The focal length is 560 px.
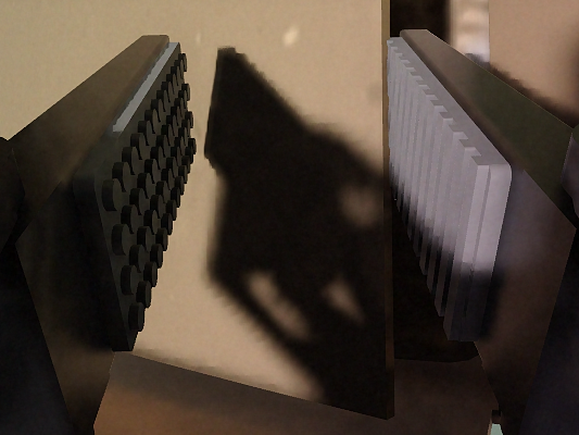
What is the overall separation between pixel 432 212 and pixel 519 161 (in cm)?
1.9

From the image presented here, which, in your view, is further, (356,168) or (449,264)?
(356,168)

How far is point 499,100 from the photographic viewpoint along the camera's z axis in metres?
0.065

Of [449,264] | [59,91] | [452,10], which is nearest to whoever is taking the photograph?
[449,264]

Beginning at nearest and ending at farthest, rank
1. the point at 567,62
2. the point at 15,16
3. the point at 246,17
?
1. the point at 567,62
2. the point at 246,17
3. the point at 15,16

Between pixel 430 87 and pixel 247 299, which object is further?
pixel 247 299

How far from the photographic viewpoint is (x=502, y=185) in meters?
0.052

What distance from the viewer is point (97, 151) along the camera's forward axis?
5.6 cm

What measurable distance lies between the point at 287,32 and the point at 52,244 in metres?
0.073

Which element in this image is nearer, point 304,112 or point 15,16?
point 304,112

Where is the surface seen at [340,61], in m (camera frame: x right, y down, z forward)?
(0.009, -0.028, 0.099)

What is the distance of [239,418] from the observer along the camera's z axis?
0.117 metres

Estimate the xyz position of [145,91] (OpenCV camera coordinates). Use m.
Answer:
(-0.019, -0.016, 0.073)

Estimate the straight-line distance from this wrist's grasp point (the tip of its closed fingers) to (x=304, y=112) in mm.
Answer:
4

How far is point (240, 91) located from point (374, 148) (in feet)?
0.111

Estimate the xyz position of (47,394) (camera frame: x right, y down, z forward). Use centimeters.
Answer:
(-2.0, 1.5, 4.7)

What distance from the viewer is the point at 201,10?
0.121 meters

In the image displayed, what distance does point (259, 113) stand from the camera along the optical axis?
11.1cm

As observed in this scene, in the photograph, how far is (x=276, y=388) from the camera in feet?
0.362

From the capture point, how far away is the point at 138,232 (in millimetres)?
66

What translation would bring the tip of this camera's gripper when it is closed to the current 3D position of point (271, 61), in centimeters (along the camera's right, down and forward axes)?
(-0.3, -0.9, 0.7)

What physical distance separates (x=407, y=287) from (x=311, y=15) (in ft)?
0.243

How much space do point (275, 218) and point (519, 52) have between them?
0.182ft

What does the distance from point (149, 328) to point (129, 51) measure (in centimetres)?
7.2

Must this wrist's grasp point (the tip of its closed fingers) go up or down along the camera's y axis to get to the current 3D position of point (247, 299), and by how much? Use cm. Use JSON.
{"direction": "down", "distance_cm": 3.8}

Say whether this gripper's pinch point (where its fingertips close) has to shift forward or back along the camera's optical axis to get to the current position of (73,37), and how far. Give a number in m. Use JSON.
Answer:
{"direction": "forward", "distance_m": 0.056}

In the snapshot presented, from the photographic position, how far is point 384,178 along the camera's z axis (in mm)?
94
